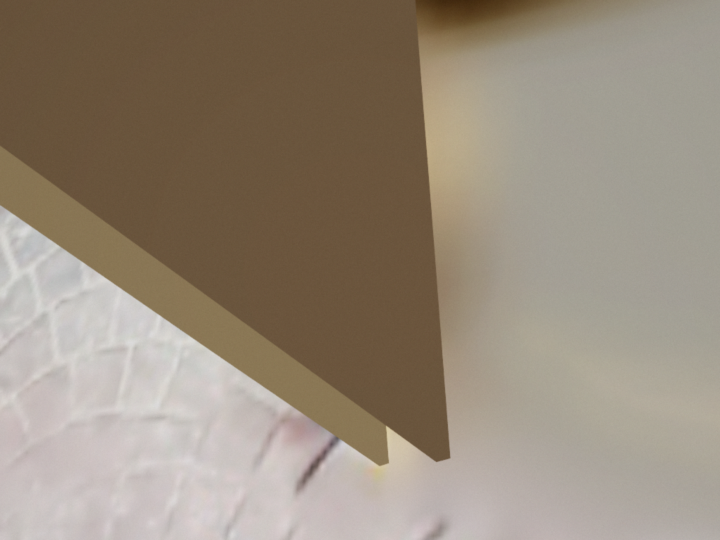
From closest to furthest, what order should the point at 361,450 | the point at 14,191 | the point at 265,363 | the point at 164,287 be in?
the point at 14,191 → the point at 164,287 → the point at 265,363 → the point at 361,450

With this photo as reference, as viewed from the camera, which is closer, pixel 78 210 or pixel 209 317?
pixel 78 210

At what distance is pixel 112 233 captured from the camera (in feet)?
6.410

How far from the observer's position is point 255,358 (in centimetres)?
213.8

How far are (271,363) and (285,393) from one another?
0.050m

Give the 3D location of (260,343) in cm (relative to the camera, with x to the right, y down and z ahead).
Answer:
(-14.6, 10.8, 216.4)

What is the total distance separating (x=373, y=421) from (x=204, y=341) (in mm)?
410

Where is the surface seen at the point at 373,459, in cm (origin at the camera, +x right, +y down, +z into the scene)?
(2.1, 30.3, 234.9)

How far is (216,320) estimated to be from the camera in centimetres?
208.7

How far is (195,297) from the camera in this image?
2065 mm

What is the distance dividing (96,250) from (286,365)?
41.0 cm

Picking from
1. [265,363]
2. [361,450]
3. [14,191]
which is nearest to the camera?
[14,191]

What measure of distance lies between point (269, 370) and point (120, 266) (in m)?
0.323

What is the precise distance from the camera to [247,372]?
2.130 m

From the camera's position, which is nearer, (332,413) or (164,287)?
(164,287)

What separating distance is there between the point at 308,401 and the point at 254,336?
0.141 metres

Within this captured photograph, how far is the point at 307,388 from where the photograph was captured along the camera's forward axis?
2.231 meters

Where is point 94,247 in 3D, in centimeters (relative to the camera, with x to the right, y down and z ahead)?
(-34.5, -2.9, 190.9)

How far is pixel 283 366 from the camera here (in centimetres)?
219.6

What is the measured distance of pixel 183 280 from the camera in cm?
205.4

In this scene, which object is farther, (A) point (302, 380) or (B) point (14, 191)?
(A) point (302, 380)

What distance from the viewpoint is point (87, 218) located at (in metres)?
1.918

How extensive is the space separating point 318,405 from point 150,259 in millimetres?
393
